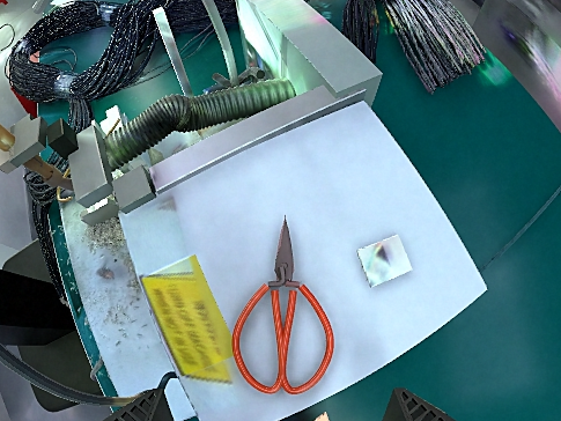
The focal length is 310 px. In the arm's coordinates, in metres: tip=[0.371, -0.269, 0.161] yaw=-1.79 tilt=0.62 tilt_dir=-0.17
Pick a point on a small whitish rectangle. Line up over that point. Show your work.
Small whitish rectangle: at (382, 264)
Spot straight below the gripper: (281, 366)
Error right in the image ≈ 0.071 m
Error up in the image ≈ 0.067 m
Image right, in the arm's axes = (cos(yaw), sin(yaw)) = (cos(-1.79), sin(-1.79)) = (-0.217, -0.976)
Image up, in the arm's axes = (-sin(yaw), cos(yaw)) = (0.976, -0.217)
Move = error right × image right + error up × image up = 0.071 × (-0.217, -0.976) + 0.067 × (0.976, -0.217) = (0.050, -0.084) m
Target = tip + move = (0.371, -0.269) + (0.050, -0.084) = (0.421, -0.353) m
Length of the move = √(0.050² + (-0.084)²) = 0.098 m
Lined up already (within 0.02 m)? 0.098 ≥ 0.02, so no
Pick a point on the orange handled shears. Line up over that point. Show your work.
Orange handled shears: at (287, 264)
Spot straight below the gripper: (281, 366)
Error right in the image ≈ 0.004 m
Error up in the image ≈ 0.069 m
Image right, in the arm's axes = (cos(yaw), sin(yaw)) = (cos(-1.79), sin(-1.79)) = (-0.217, -0.976)
Image up, in the arm's axes = (-sin(yaw), cos(yaw)) = (0.976, -0.217)
Move = error right × image right + error up × image up = 0.004 × (-0.217, -0.976) + 0.069 × (0.976, -0.217) = (0.066, -0.019) m
Target = tip + move = (0.371, -0.269) + (0.066, -0.019) = (0.437, -0.288) m
Length of the move = √(0.066² + (-0.019)²) = 0.069 m
Lined up already (within 0.02 m)? 0.069 ≥ 0.02, so no
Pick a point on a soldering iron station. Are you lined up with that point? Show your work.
Soldering iron station: at (97, 175)
Spot straight below the gripper: (281, 366)
Error right in the image ≈ -0.147 m
Error up in the image ≈ 0.133 m
Image right, in the arm's axes = (cos(yaw), sin(yaw)) = (cos(-1.79), sin(-1.79)) = (-0.217, -0.976)
Image up, in the arm's axes = (-sin(yaw), cos(yaw)) = (0.976, -0.217)
Move = error right × image right + error up × image up = -0.147 × (-0.217, -0.976) + 0.133 × (0.976, -0.217) = (0.162, 0.115) m
Target = tip + move = (0.371, -0.269) + (0.162, 0.115) = (0.533, -0.154) m
Length of the move = √(0.162² + 0.115²) = 0.199 m
Lined up (within 0.02 m)? 0.199 ≥ 0.02, so no
